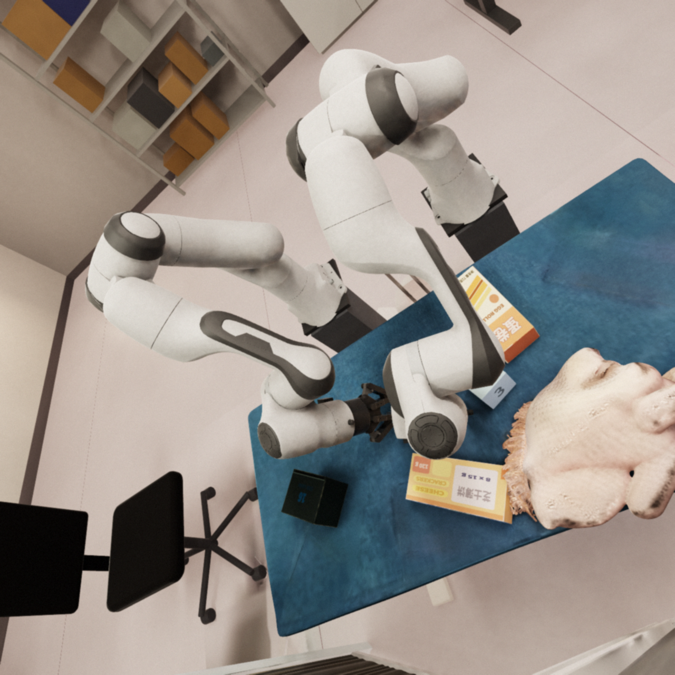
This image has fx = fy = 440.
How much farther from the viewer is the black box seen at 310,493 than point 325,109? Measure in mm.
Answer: roughly 347 mm
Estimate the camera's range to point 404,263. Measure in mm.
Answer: roughly 616 mm
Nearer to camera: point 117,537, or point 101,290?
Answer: point 101,290
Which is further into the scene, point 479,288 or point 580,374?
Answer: point 479,288
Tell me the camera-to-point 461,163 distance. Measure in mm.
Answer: roughly 1023 mm
